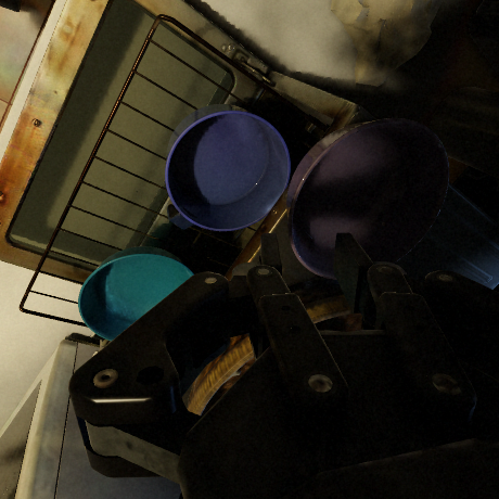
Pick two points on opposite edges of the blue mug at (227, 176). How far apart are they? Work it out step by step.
Actual size ≈ 11.1 cm
Edge pixels: (227, 104), (227, 231)
Apparent size = 231 − 104 = 127 px
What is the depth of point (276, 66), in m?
0.459
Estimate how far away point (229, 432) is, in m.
0.070
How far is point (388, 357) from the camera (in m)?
0.090
